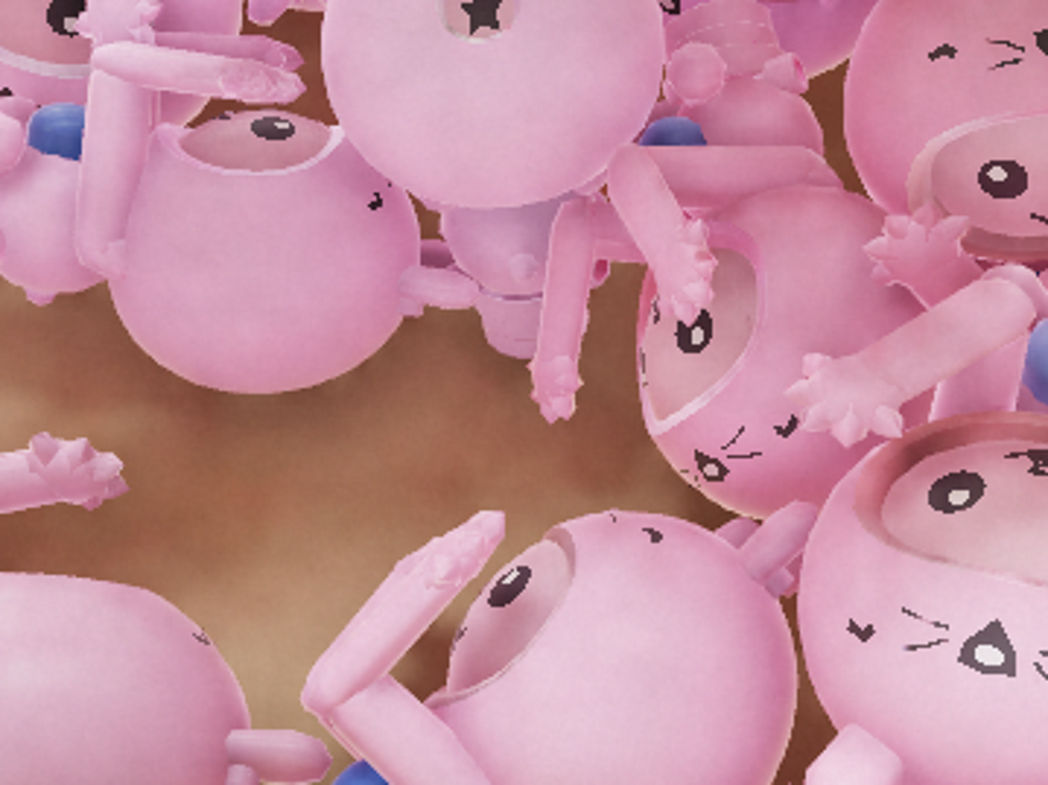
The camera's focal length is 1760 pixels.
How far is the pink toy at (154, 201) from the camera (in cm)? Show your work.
Real size ≈ 6.2 cm
Edges: (92, 73), (248, 393)
Size in the image = √((248 − 92)² + (393 − 73)²) = 356 px
Distance from the camera = focal length × real size ÷ size in the image = 1760 × 6.2 ÷ 356 = 30.7 cm
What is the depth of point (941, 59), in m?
0.280
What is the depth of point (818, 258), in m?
0.284
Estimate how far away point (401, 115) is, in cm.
29.2
